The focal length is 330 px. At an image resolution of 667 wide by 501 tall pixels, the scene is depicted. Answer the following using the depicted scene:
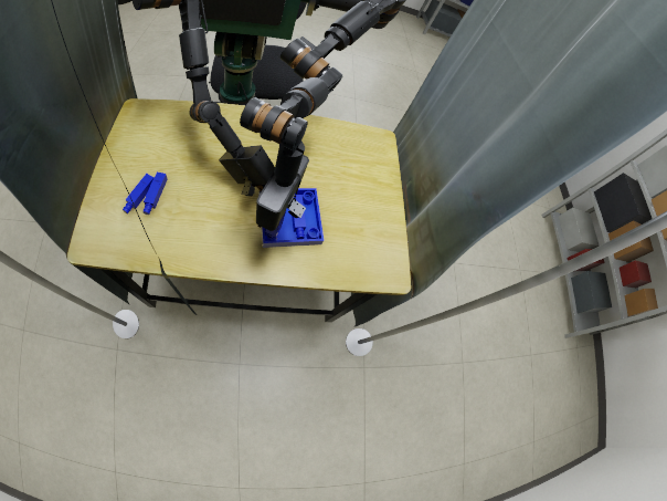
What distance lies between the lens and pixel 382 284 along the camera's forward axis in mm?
890

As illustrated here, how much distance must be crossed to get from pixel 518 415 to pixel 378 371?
3.403 feet

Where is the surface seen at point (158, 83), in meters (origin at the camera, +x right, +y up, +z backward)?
(-1.206, 1.150, -1.821)

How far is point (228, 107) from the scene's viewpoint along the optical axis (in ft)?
3.199

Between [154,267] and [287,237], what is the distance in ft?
1.189

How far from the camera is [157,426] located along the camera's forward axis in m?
1.172

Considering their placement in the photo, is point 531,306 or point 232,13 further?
point 531,306

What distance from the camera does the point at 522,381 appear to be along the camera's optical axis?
173.0cm

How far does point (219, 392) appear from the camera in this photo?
1313 millimetres

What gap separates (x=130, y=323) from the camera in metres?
1.294

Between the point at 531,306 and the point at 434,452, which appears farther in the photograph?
the point at 531,306

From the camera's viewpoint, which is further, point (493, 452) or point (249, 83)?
point (493, 452)

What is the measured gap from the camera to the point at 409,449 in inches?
55.94

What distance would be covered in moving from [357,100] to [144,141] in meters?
1.709

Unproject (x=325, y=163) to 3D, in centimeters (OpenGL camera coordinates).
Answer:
(-2.6, 27.1, -98.8)

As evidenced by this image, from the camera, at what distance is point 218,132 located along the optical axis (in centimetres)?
68.0

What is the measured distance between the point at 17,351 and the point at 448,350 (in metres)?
2.347
